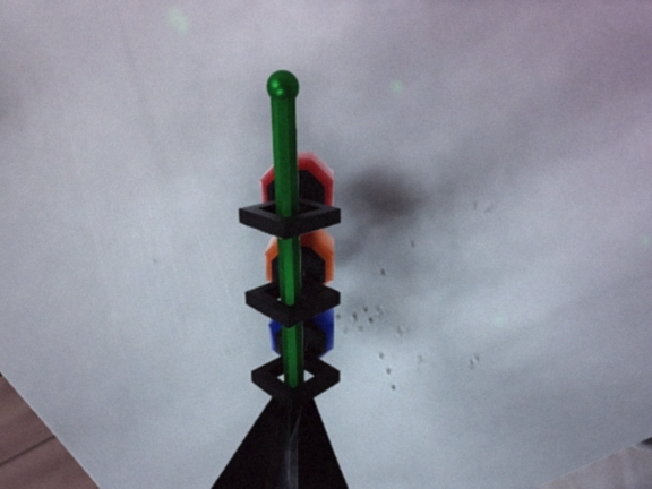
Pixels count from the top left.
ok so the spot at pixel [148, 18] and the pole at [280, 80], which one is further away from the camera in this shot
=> the spot at pixel [148, 18]
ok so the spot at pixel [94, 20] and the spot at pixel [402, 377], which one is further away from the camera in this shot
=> the spot at pixel [402, 377]
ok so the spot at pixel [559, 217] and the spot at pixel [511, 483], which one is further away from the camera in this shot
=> the spot at pixel [511, 483]
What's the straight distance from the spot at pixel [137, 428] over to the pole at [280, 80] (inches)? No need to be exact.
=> 6 inches
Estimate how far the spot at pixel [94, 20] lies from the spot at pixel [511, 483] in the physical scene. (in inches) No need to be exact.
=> 8 inches
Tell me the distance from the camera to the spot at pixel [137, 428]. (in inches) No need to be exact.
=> 6 inches
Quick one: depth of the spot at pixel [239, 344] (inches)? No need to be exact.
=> 6 inches
